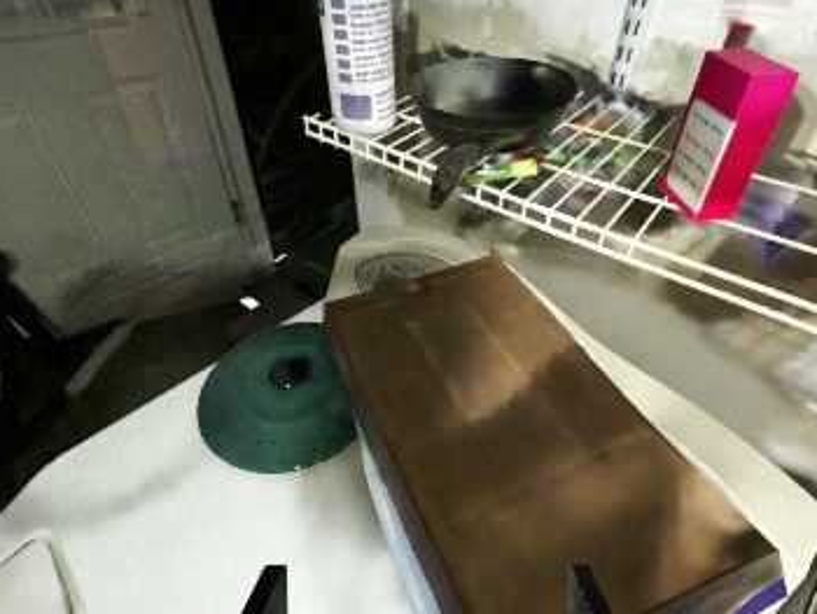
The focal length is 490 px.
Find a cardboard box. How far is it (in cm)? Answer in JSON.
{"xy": [526, 461], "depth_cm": 27.5}
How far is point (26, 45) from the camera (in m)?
1.36
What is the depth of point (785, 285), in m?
0.66
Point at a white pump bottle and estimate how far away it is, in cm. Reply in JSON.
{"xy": [358, 59], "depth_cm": 52.8}
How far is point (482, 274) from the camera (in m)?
0.42
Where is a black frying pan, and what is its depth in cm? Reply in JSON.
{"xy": [510, 89], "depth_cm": 63.7}
